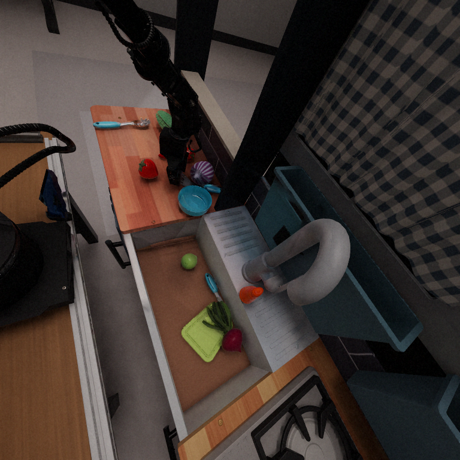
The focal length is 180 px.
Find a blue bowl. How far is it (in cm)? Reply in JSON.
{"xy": [191, 194], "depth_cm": 42.4}
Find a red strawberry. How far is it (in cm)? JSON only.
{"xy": [146, 168], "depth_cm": 37.8}
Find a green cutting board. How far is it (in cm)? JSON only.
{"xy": [206, 339], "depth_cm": 37.6}
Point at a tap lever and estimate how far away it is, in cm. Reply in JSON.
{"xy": [272, 282], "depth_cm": 31.3}
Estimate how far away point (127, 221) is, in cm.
35.1
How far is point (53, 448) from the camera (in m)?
0.217
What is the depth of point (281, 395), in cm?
28.1
